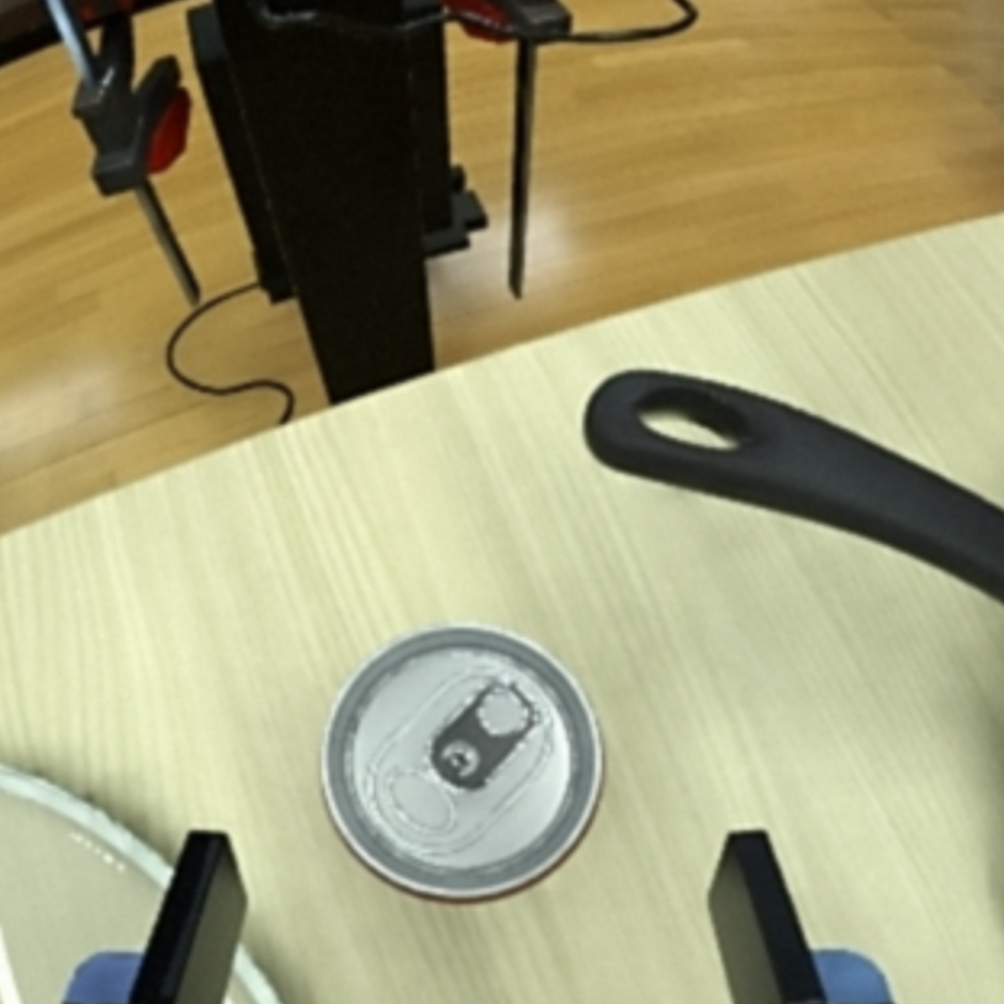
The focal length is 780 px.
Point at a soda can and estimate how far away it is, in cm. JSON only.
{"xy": [407, 764], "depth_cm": 14.3}
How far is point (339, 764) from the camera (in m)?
0.143
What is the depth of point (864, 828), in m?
0.225
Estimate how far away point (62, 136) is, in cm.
149.8
